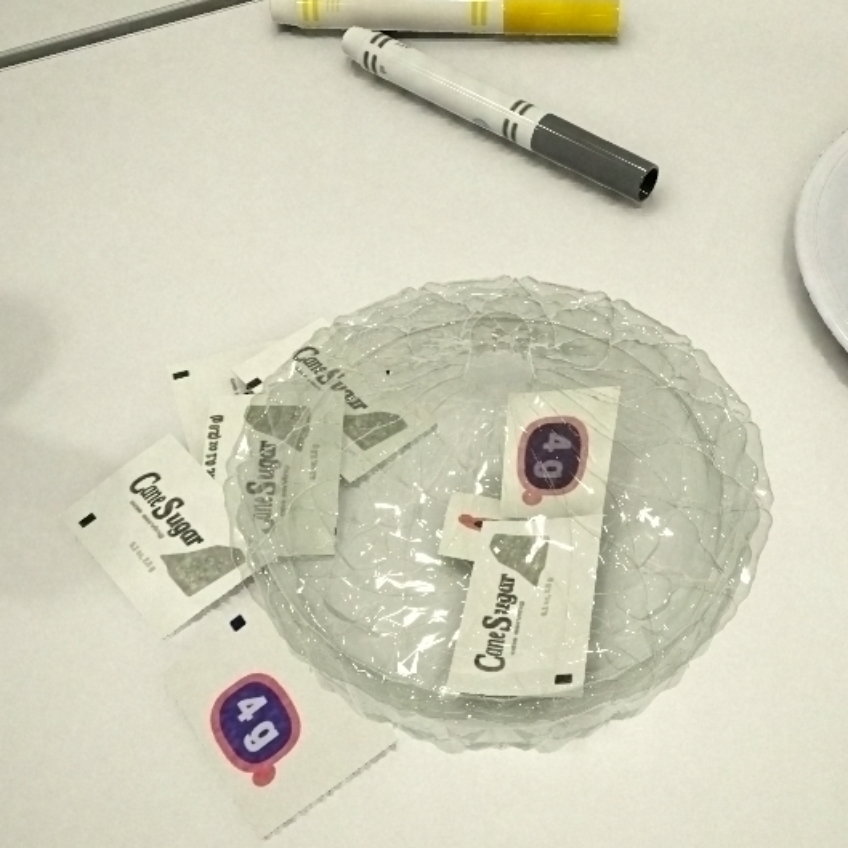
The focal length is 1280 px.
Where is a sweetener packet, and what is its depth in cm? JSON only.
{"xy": [185, 555], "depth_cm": 35.0}
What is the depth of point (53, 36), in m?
0.508
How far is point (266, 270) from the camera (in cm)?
42.7
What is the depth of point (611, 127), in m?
0.478
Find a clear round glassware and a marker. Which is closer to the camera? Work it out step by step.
Clear round glassware: pixel (366, 492), depth ≈ 28.1 cm
Marker: pixel (480, 20), depth ≈ 50.3 cm
Depths: 28.1 < 50.3
Answer: clear round glassware
